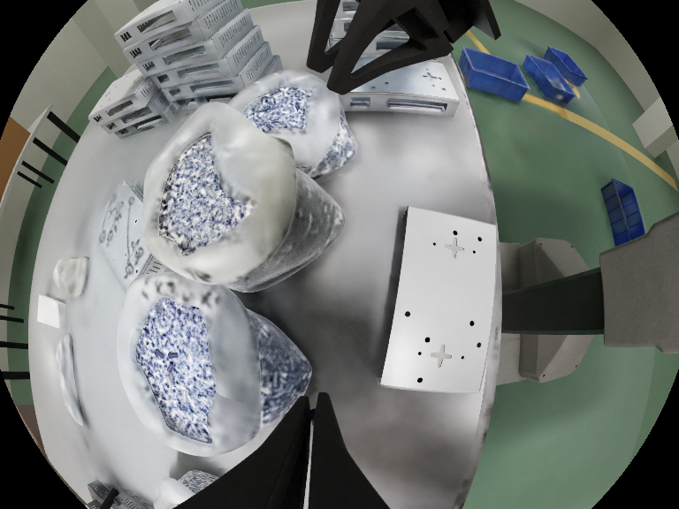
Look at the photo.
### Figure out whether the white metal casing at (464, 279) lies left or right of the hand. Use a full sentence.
In this image, the white metal casing at (464, 279) sits on the gripper's right.

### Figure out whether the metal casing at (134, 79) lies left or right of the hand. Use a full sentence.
In this image, the metal casing at (134, 79) sits on the gripper's left.

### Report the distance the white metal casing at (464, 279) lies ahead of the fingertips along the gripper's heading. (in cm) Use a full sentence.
The axial distance from the jaws to the white metal casing at (464, 279) is 9.4 centimeters.

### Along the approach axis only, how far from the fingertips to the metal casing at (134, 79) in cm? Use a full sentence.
The metal casing at (134, 79) lies ahead of the gripper tips, along the gripper axis, by 18.8 centimeters.

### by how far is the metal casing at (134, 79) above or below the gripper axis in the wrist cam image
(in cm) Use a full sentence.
Relative to where the jaws point in the wrist view, the metal casing at (134, 79) is 25.6 centimeters up.

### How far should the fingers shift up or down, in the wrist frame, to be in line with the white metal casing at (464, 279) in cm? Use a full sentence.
The vertical component of the white metal casing at (464, 279)'s offset from the gripper axis, in the wrist image, is 1.2 centimeters up.

